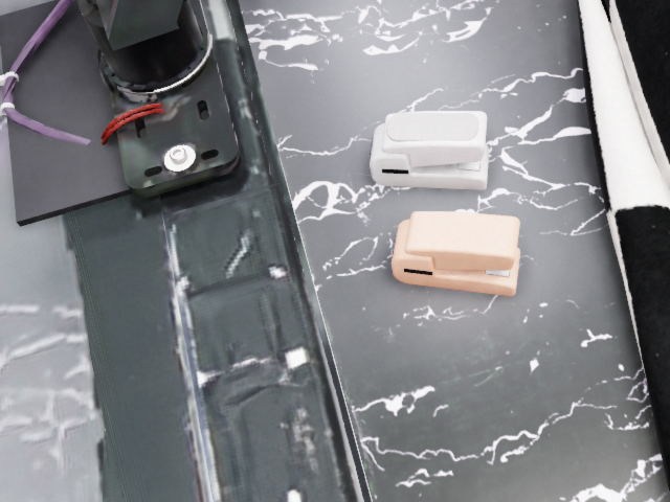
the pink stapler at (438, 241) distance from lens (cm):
45.9
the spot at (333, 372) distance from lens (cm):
48.3
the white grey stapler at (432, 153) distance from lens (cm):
49.4
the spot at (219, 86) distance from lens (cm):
56.6
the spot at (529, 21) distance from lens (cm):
57.9
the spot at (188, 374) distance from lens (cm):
48.7
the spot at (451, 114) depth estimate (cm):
49.5
